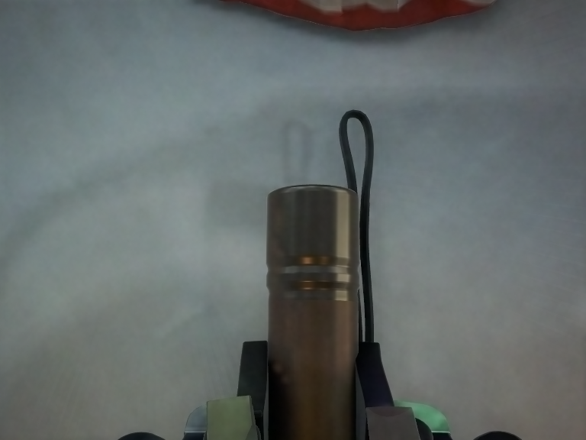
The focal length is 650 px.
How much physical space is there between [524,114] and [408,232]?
64 millimetres

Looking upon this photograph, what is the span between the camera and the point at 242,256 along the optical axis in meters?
0.234

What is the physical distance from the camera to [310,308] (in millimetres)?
171

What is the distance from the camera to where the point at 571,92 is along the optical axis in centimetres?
24.7

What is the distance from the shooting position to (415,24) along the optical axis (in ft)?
0.810

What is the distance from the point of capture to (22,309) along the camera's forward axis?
0.230m

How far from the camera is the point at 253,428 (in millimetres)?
133

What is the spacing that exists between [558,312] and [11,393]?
194 mm

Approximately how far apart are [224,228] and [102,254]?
1.76 inches

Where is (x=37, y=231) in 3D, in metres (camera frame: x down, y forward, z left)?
(0.004, 0.235, 0.092)

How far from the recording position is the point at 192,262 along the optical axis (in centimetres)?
23.4

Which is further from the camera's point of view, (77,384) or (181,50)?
(181,50)

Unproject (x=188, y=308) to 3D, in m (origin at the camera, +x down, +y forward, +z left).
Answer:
(0.031, 0.231, 0.037)

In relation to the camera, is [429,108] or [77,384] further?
[429,108]

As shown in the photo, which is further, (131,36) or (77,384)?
(131,36)

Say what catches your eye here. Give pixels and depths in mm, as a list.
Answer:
- flashlight (313,399): 167 mm

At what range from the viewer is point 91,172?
239 millimetres

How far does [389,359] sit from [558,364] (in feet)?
0.195
